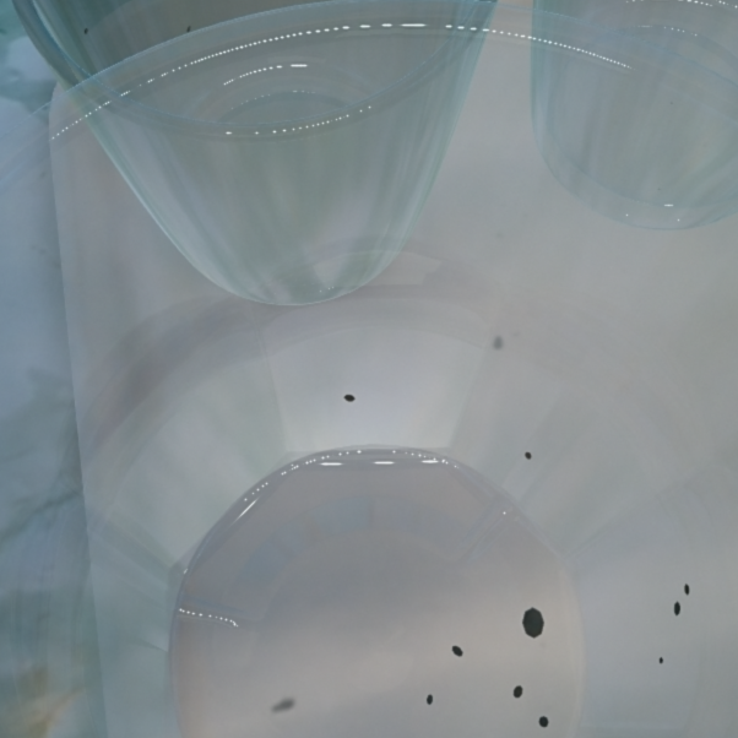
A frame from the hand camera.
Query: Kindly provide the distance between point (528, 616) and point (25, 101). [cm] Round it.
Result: Straight line: 17 centimeters.
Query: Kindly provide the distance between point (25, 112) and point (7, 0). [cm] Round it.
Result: Straight line: 3 centimeters.
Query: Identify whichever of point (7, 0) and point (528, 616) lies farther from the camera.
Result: Point (7, 0) is the farther one.
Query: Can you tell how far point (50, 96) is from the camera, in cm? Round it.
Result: 23 centimeters or so.
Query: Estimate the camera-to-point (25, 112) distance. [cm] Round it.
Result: I'd estimate 23 centimeters.
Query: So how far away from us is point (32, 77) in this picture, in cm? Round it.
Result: That's 23 centimeters.
